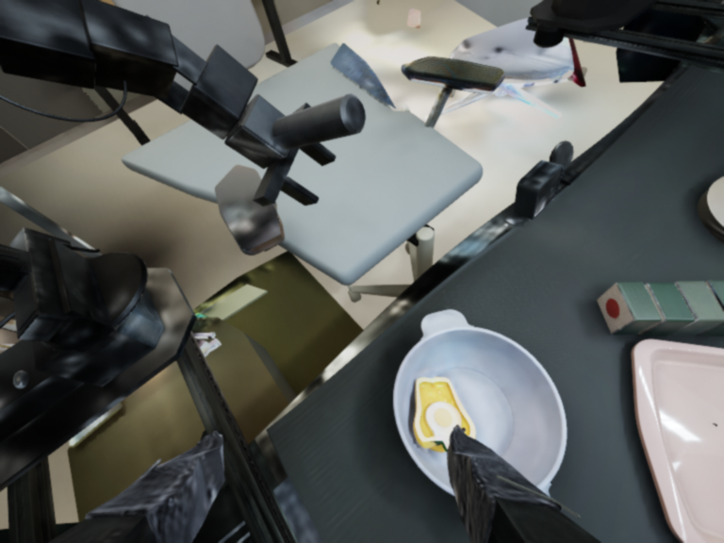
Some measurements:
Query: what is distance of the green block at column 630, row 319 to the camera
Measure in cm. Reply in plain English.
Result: The distance from the camera to the green block at column 630, row 319 comes out to 25.6 centimetres.
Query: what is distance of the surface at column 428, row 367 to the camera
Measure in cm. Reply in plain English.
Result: The distance from the camera to the surface at column 428, row 367 comes out to 27.7 centimetres.
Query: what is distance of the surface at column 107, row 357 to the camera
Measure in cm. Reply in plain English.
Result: The distance from the camera to the surface at column 107, row 357 comes out to 29.1 centimetres.
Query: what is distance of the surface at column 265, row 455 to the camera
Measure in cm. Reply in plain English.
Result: The distance from the camera to the surface at column 265, row 455 comes out to 27.4 centimetres.
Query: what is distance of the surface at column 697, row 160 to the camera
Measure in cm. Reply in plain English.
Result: The distance from the camera to the surface at column 697, row 160 comes out to 37.6 centimetres.
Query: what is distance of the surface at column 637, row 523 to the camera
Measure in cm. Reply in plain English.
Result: The distance from the camera to the surface at column 637, row 523 comes out to 21.3 centimetres.
